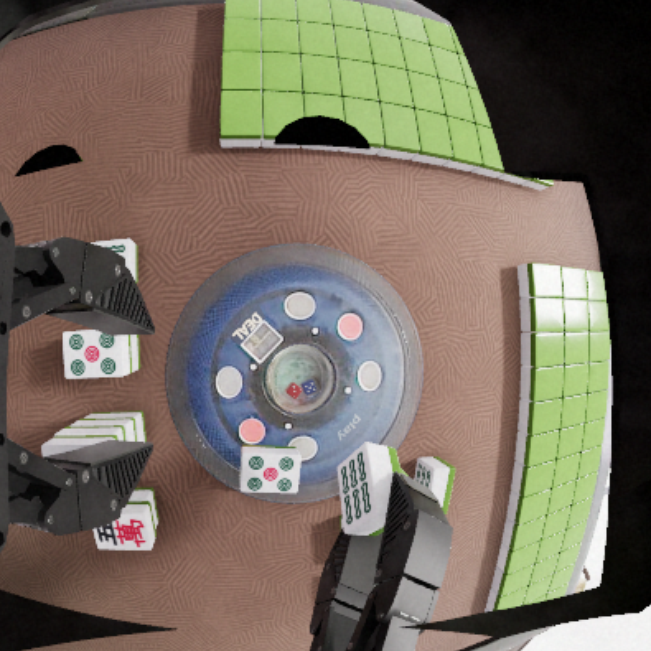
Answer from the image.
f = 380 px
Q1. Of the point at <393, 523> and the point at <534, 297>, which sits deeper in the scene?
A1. Between the point at <393, 523> and the point at <534, 297>, the greater distance from the camera belongs to the point at <534, 297>.

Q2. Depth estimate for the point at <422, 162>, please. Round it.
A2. The camera sees the point at <422, 162> at a depth of 36 centimetres.

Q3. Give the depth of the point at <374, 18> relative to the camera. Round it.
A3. Seen from the camera, the point at <374, 18> lies at a depth of 33 centimetres.

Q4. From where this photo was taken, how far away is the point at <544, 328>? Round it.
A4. The camera sees the point at <544, 328> at a depth of 37 centimetres.

